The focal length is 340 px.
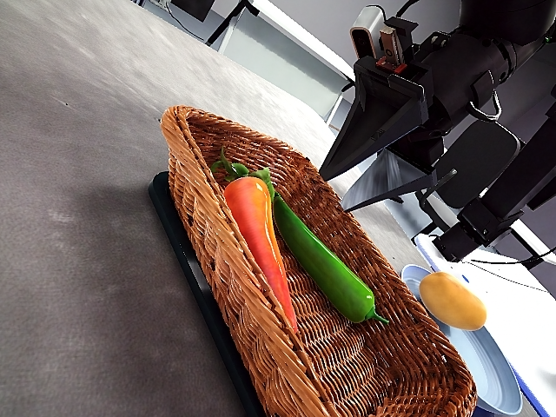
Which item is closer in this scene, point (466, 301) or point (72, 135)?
point (72, 135)

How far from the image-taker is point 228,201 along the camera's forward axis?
283 millimetres

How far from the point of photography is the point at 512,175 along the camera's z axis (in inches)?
21.70

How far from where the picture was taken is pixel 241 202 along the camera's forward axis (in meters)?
0.277

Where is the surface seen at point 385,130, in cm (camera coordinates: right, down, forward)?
(7.0, -5.1, 22.3)

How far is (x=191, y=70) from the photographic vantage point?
1.799 feet

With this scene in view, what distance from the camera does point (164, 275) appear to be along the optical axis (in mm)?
242

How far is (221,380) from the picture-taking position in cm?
21.4

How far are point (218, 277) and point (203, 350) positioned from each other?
4.7 cm

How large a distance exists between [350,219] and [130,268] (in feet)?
0.696

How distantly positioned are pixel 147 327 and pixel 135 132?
206mm

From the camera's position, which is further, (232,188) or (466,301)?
(466,301)

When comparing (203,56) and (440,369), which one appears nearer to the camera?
(440,369)

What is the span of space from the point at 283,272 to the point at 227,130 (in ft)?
0.471

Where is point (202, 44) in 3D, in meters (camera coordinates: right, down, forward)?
(-0.150, -0.327, 0.685)

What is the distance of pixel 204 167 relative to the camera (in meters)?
0.230

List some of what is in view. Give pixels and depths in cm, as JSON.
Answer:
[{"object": "green chili pepper", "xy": [336, 285], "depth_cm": 29.1}, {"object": "potato", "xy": [445, 301], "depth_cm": 43.5}]

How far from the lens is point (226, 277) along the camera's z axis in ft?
0.753
